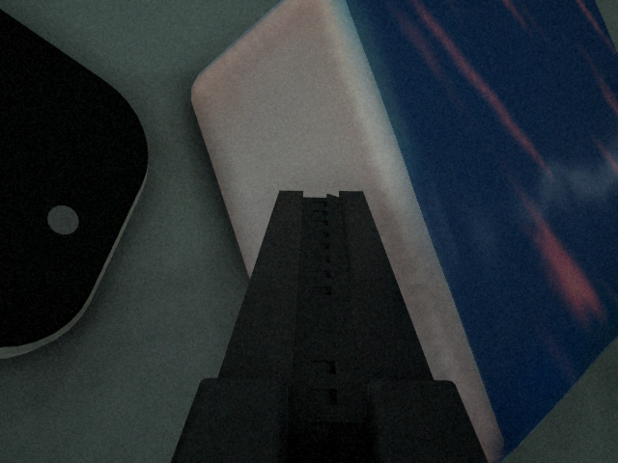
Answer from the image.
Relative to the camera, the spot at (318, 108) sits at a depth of 0.127 m.
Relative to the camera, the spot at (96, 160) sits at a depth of 0.125 m.
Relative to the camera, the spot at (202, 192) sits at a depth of 0.156 m.
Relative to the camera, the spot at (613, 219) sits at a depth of 0.168 m.
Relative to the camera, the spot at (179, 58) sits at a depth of 0.163 m.
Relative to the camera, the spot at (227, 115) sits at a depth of 0.148 m.
